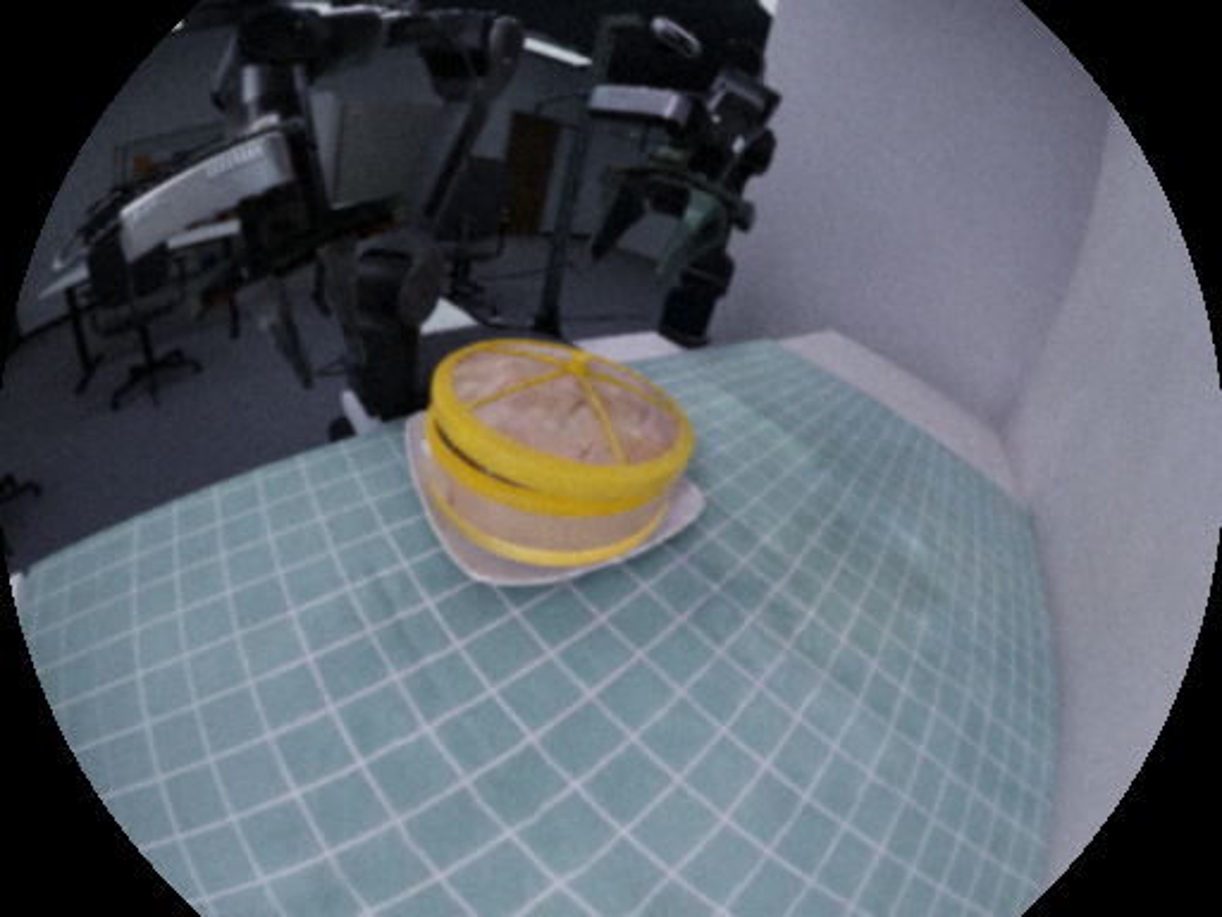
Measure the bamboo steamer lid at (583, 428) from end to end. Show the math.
Physical size ≈ 20.1 cm
Edges: (432, 378), (687, 463)
Apparent size = sqrt((687 - 432)^2 + (463 - 378)^2) = 269 px
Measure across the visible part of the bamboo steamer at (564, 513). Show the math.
Physical size ≈ 17.7 cm
Edges: (427, 467), (641, 540)
Apparent size = sqrt((641 - 427)^2 + (540 - 467)^2) = 226 px
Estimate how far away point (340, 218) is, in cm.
17.1
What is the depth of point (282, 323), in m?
0.174
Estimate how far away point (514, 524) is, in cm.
27.8
